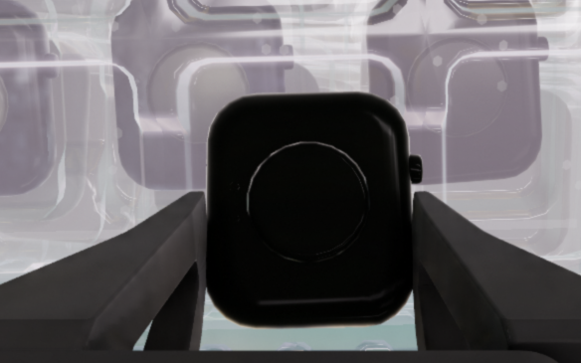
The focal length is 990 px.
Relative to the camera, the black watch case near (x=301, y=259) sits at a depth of eighteen centimetres.
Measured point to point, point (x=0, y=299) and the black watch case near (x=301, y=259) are seven centimetres apart.
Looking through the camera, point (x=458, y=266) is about thirteen centimetres away.
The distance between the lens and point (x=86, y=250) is fourteen centimetres.
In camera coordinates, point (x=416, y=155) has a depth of nineteen centimetres.
